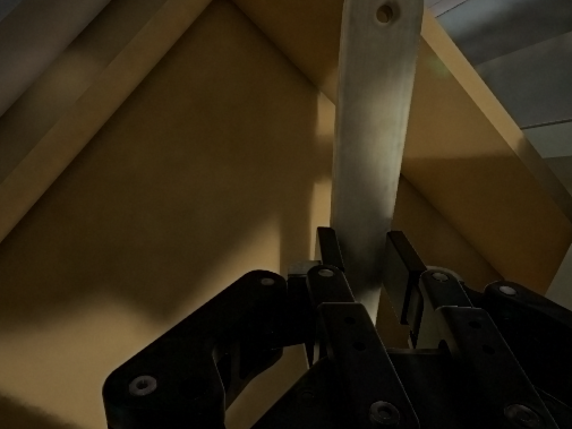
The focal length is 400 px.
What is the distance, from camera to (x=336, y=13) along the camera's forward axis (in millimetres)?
207

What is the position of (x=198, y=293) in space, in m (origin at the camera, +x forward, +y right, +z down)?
(0.251, -0.054, 0.049)

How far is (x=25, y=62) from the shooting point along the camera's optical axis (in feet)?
0.367

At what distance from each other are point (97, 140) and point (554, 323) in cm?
22.3

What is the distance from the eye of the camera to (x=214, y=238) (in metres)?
0.254

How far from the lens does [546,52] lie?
0.313 m

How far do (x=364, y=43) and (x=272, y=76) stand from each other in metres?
0.125

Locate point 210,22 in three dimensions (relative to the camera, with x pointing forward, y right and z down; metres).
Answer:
(0.247, -0.046, -0.117)

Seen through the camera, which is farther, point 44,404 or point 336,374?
point 44,404

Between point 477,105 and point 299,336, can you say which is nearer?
point 299,336

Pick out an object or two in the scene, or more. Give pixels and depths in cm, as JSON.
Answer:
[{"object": "wooden spoon", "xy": [374, 77], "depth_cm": 15.1}]

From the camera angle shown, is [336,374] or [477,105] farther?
[477,105]

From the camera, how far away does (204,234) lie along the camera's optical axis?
0.824ft

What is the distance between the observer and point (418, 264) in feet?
0.453

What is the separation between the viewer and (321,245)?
14.9 cm

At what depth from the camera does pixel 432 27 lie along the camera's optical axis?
0.188 metres

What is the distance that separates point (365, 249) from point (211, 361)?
0.308 ft

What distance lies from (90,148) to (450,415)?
0.216 metres
